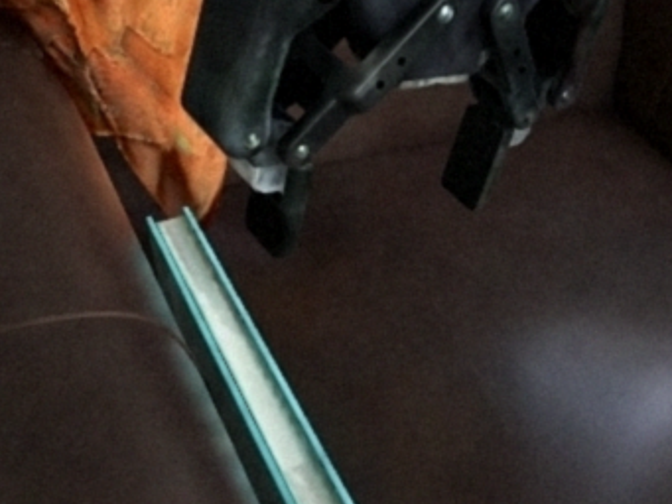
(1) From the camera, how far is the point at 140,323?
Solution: Around 0.36 metres.
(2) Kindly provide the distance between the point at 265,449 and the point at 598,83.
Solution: Around 0.69 metres.
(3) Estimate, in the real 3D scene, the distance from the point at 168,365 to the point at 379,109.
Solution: Around 0.48 metres.
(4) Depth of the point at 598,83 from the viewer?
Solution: Around 0.89 metres.
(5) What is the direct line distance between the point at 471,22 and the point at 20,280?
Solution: Around 0.23 metres.
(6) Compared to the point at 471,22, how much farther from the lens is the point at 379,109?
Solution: Around 0.53 metres.
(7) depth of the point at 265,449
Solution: Around 0.36 metres.
